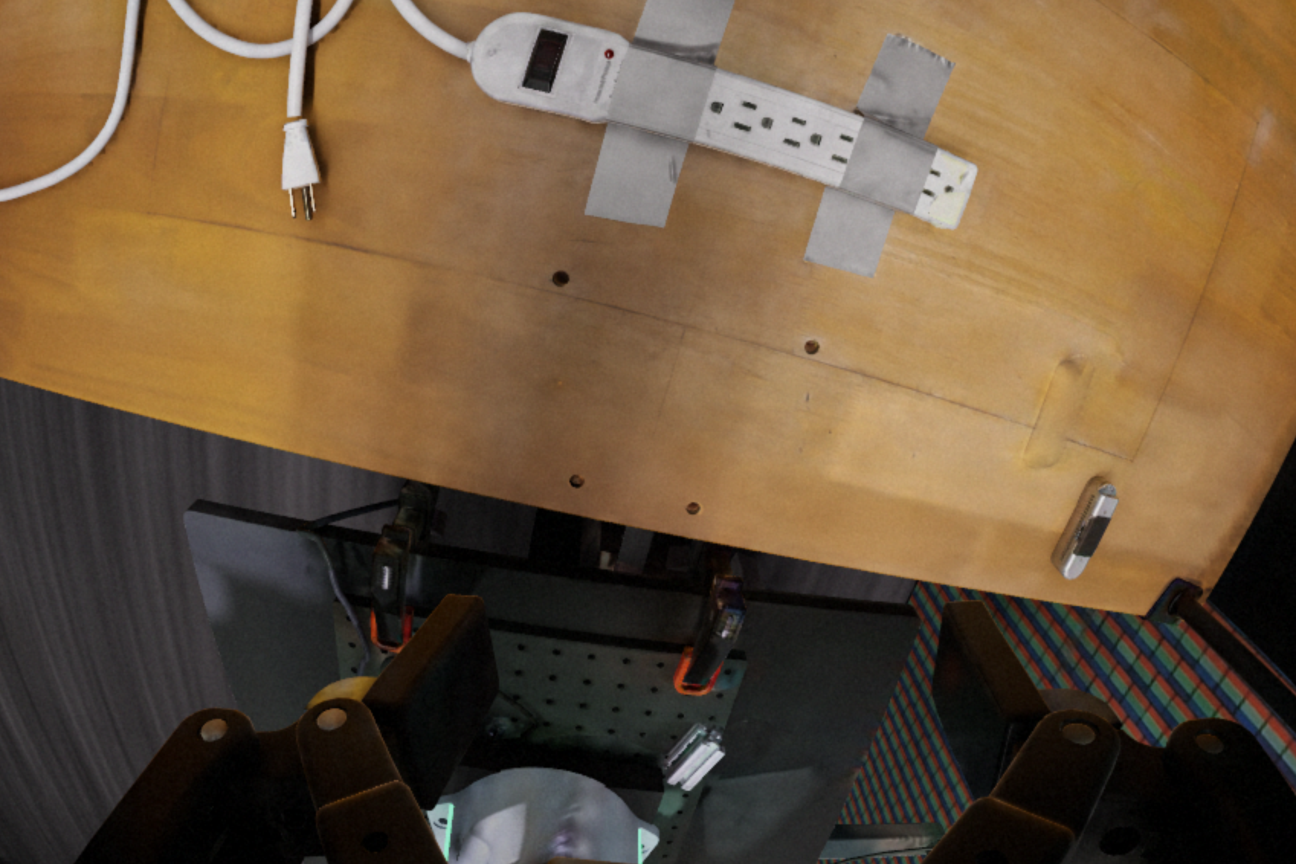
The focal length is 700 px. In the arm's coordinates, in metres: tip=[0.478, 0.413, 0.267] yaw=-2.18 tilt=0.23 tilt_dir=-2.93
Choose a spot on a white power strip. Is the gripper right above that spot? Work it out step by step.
White power strip: at (588, 57)
Spot straight below the gripper: (652, 298)
Error right in the picture ≈ -0.030 m
Error up in the picture ≈ 0.140 m
Picture right, in the arm's axes = (cos(yaw), sin(yaw)) = (cos(-2.18), sin(-2.18)) = (-0.572, -0.820)
Picture up, in the arm's axes = (-sin(yaw), cos(yaw)) = (0.820, -0.572)
Move = error right × picture right + error up × picture up = -0.030 × (-0.572, -0.820) + 0.140 × (0.820, -0.572) = (0.132, -0.055) m
New position = tip + move = (0.478, 0.413) + (0.132, -0.055) = (0.610, 0.358) m
Distance to move = √(0.132² + (-0.055)²) = 0.143 m
Lined up (within 0.02 m)? 0.143 ≥ 0.02, so no
